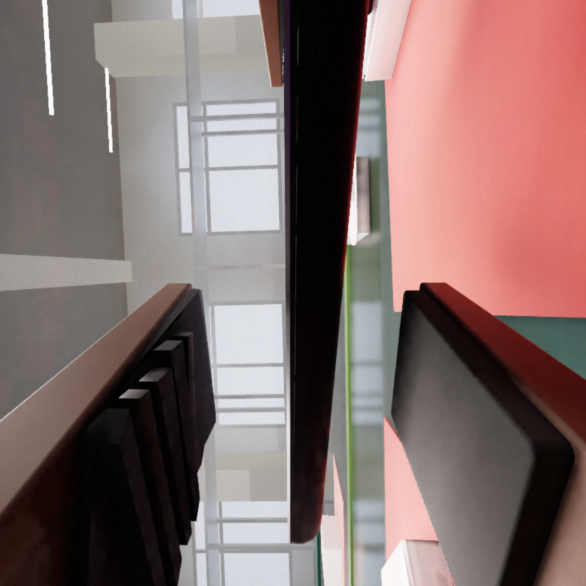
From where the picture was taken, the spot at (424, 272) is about 351 mm away.
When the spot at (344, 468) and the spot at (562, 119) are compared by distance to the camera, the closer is the spot at (562, 119).
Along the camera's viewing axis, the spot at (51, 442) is 27 mm out.
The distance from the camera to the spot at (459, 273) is 275 mm.
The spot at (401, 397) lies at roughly 63 mm from the camera.
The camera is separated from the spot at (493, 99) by 223 mm.
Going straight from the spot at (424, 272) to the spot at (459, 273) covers 76 mm.
